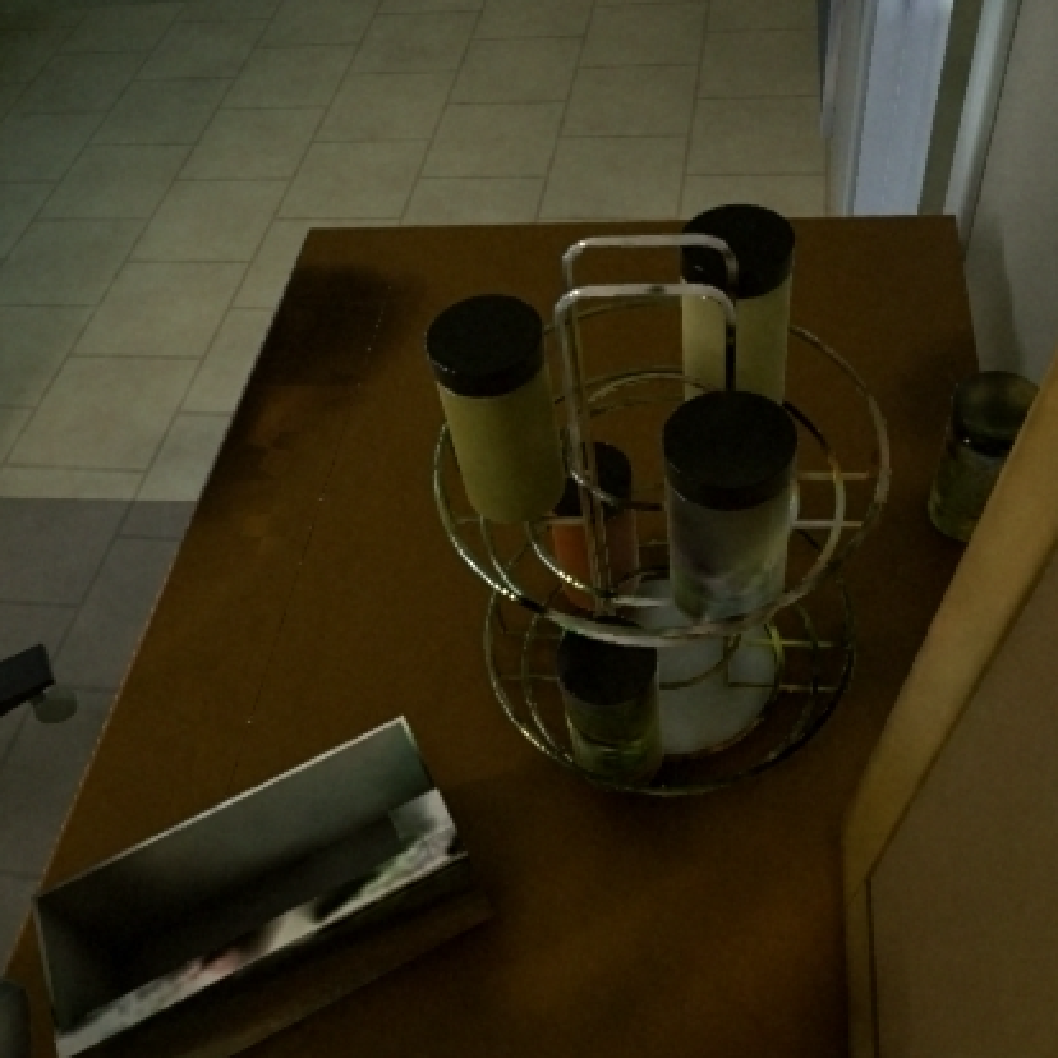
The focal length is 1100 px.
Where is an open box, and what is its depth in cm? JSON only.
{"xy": [129, 1005], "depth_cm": 41.9}
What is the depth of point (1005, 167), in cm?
74.9
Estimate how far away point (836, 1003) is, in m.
0.462
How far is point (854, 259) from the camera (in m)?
0.750
